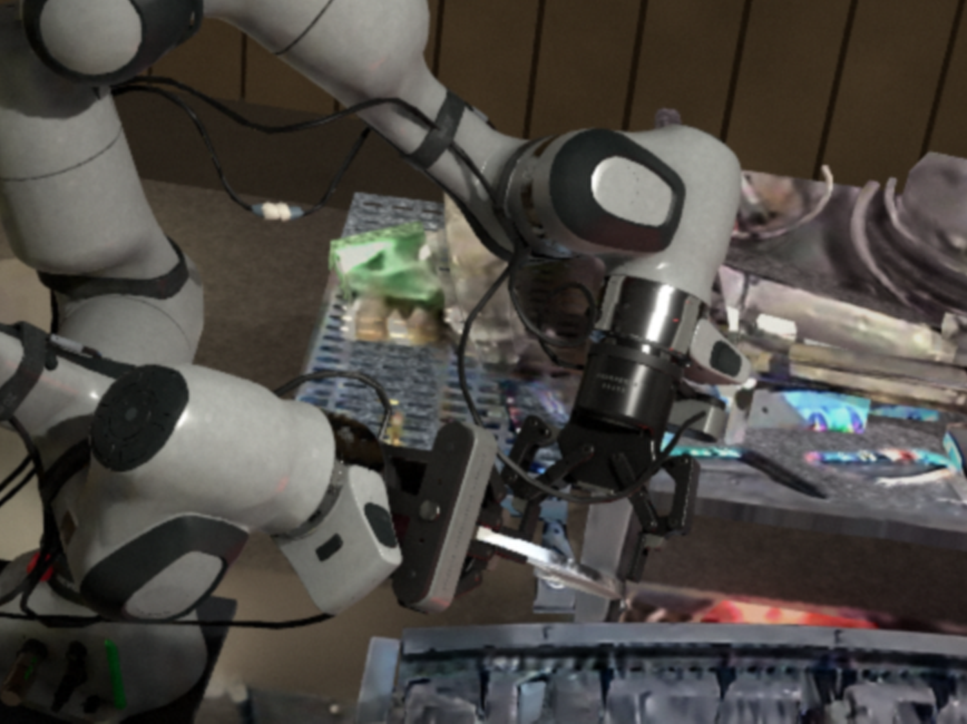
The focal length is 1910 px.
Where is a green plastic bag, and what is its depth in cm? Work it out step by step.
Location: (378, 258)
Edges: (344, 290), (435, 269)
Span in the image = √((435 - 344)² + (290 - 269)²) = 93 px
Real span ≈ 10.6 cm
Depth = focal length × real span / span in the image = 1910 × 10.6 / 93 = 217.7 cm
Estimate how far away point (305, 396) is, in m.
1.98
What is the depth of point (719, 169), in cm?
148.7
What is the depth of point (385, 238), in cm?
218.4
